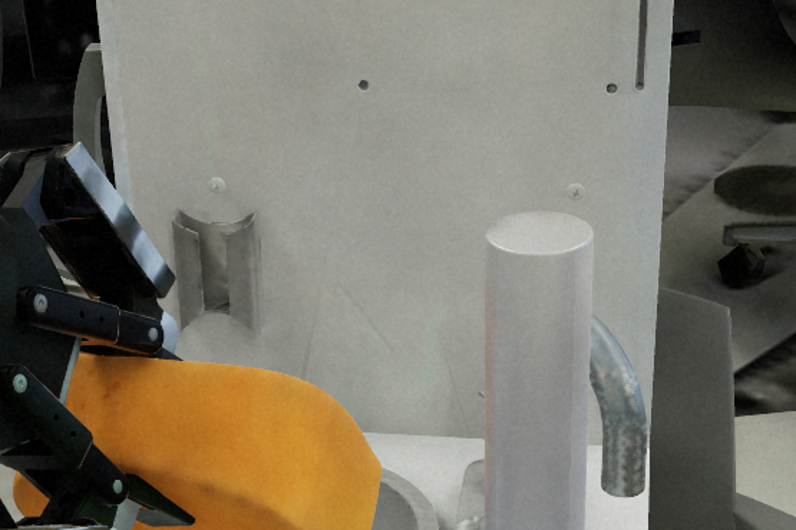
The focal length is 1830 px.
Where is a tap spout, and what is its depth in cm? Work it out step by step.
Position in the image: (618, 471)
Opposite edges: (610, 331), (628, 496)
Size in pixels = √((628 − 610)² + (496 − 331)²) = 166 px
Physical size ≈ 7.5 cm
Distance = focal length × physical size / size in pixels = 1830 × 7.5 / 166 = 82.7 cm
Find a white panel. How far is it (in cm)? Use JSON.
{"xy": [99, 60], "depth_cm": 100.9}
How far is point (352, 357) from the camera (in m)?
1.036
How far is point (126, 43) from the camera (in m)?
0.971
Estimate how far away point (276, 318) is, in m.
1.034
